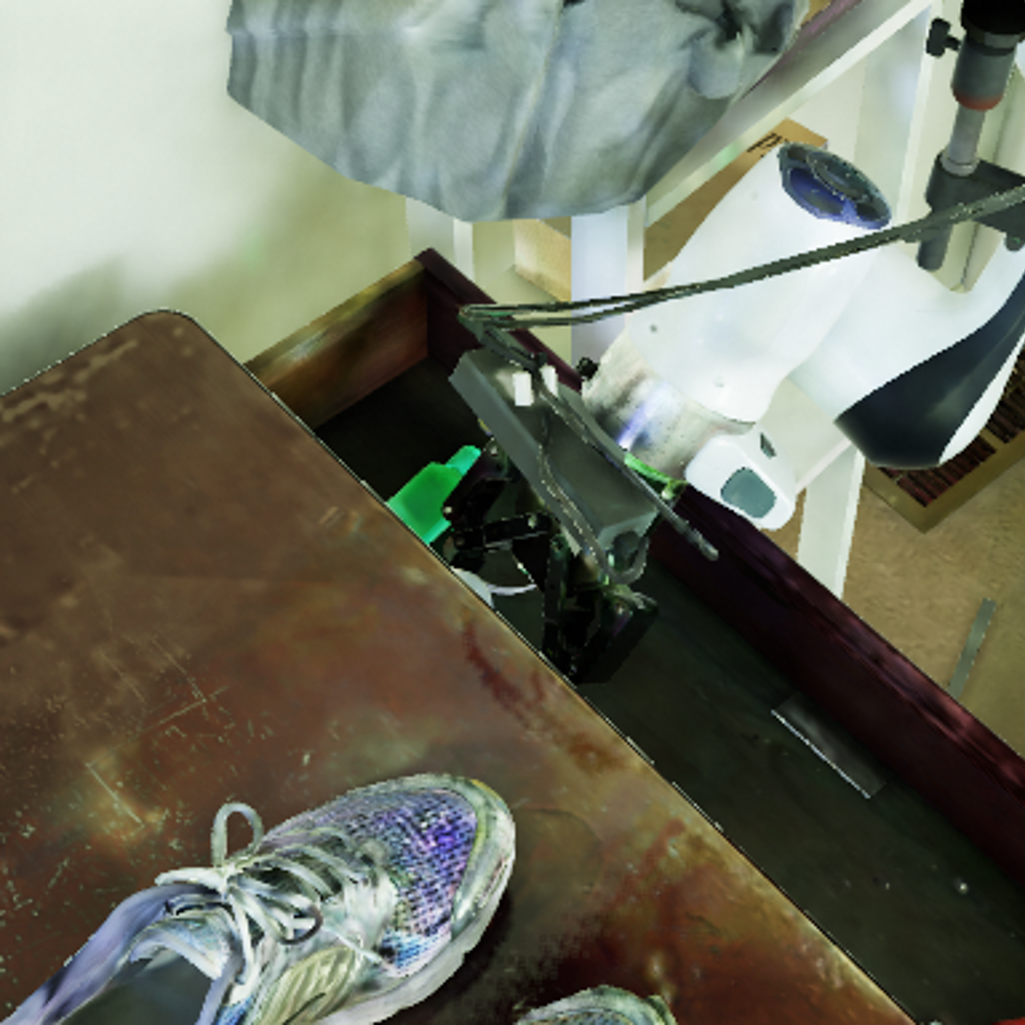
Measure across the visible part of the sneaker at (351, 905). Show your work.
Real size ≈ 19.5 cm
Endpoints: (80, 948), (506, 881)
Apparent size = √((506 - 80)² + (948 - 881)²) = 431 px
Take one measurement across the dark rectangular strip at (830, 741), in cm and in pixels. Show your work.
Real size ≈ 7.6 cm
Endpoints: (784, 700), (880, 786)
Apparent size = √((880 - 784)² + (786 - 700)²) = 129 px
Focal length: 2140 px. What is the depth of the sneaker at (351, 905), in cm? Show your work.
Depth = focal length · real size / apparent size = 2140 · 19.5 / 431 = 96.8 cm
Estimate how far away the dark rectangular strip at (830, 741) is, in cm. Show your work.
Depth = focal length · real size / apparent size = 2140 · 7.6 / 129 = 126.1 cm
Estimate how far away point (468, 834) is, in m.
1.00
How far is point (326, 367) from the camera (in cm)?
132.0
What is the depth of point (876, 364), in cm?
115.8
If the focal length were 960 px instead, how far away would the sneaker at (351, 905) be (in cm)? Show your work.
Depth = focal length · real size / apparent size = 960 · 19.5 / 431 = 43.4 cm
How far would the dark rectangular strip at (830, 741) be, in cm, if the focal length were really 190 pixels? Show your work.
Depth = focal length · real size / apparent size = 190 · 7.6 / 129 = 11.2 cm
